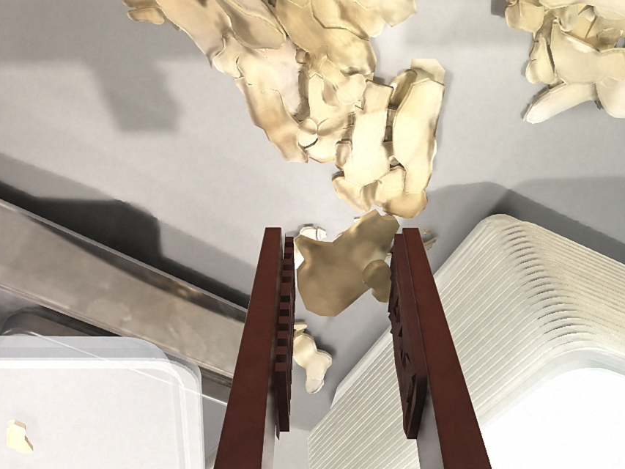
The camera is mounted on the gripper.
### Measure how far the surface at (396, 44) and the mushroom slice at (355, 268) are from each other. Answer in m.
0.172

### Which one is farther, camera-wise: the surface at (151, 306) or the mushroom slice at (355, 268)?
surface at (151, 306)

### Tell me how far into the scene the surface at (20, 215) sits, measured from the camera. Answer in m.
0.304

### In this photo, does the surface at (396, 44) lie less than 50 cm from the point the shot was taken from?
yes

